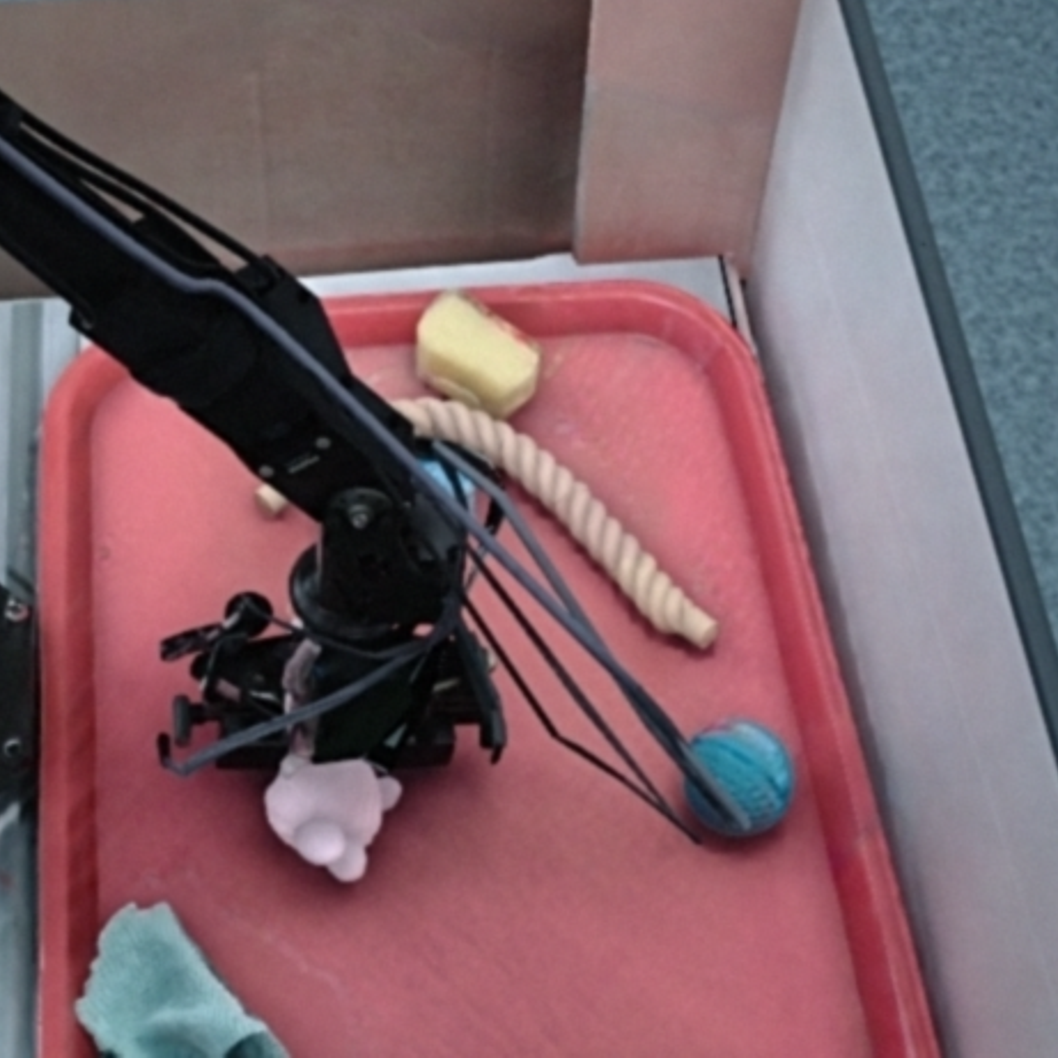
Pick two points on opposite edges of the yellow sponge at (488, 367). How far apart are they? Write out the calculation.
True size ≈ 5.7 cm
Endpoints: (420, 319), (529, 396)
Apparent size = √((529 - 420)² + (396 - 319)²) = 133 px
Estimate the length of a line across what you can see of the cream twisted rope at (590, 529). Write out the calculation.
True size ≈ 15.7 cm
Endpoints: (424, 397), (718, 632)
Apparent size = √((718 - 424)² + (632 - 397)²) = 376 px
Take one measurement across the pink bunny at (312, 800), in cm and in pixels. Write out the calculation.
True size ≈ 4.2 cm
Endpoints: (273, 781), (376, 833)
Apparent size = √((376 - 273)² + (833 - 781)²) = 115 px
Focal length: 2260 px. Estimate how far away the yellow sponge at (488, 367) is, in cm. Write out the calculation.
Distance from the camera = focal length · true size / apparent size = 2260 · 5.7 / 133 = 96.9 cm
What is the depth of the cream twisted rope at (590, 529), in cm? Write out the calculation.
Distance from the camera = focal length · true size / apparent size = 2260 · 15.7 / 376 = 94.4 cm
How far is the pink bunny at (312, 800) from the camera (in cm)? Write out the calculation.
Distance from the camera = focal length · true size / apparent size = 2260 · 4.2 / 115 = 82.5 cm
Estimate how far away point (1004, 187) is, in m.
2.081
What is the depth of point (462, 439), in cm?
93.3
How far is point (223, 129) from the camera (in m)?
0.970
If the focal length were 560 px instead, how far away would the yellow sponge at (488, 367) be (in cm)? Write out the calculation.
Distance from the camera = focal length · true size / apparent size = 560 · 5.7 / 133 = 24.0 cm
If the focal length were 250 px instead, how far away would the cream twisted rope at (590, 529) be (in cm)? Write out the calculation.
Distance from the camera = focal length · true size / apparent size = 250 · 15.7 / 376 = 10.4 cm
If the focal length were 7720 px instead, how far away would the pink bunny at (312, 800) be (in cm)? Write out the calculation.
Distance from the camera = focal length · true size / apparent size = 7720 · 4.2 / 115 = 281.9 cm
